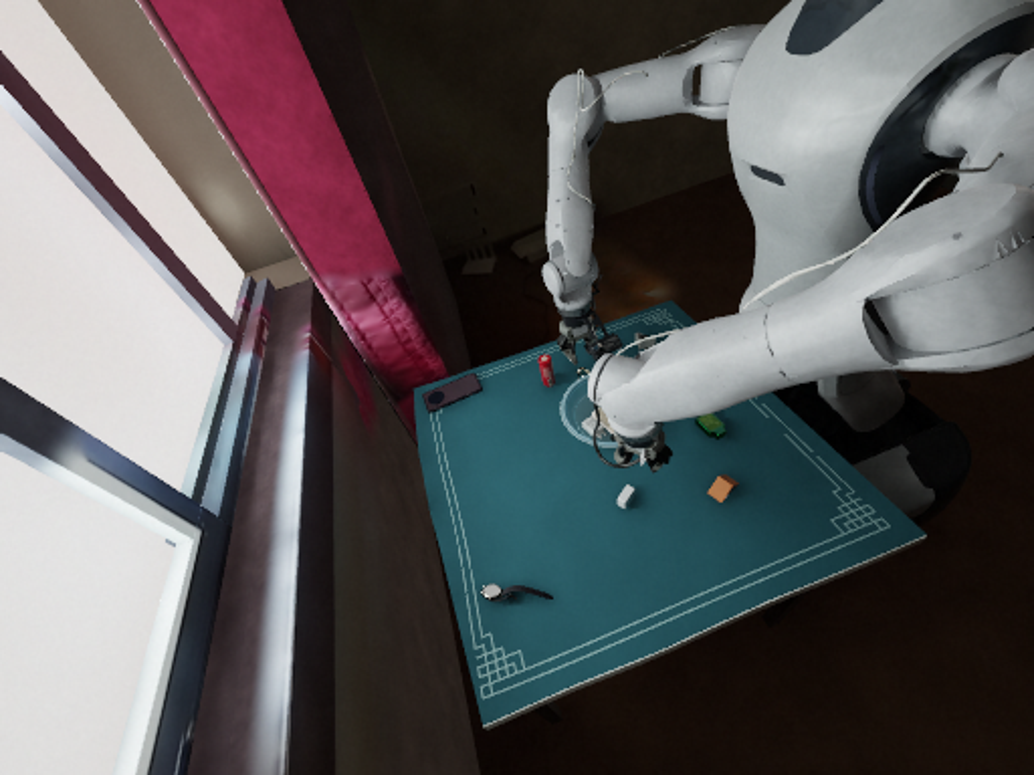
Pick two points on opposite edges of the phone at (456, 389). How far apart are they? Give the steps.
True span ≈ 15.4 cm
Edge pixels: (426, 403), (478, 381)
Span in pixels = sqrt((478 - 426)^2 + (403 - 381)^2) = 56 px
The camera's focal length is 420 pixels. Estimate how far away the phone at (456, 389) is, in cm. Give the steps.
Distance from the camera = focal length * true span / span in pixels = 420 * 15.4 / 56 = 115.5 cm
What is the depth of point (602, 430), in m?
0.970
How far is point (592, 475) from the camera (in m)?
0.911
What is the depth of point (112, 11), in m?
0.951
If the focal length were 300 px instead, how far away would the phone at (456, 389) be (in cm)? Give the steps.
Distance from the camera = focal length * true span / span in pixels = 300 * 15.4 / 56 = 82.5 cm
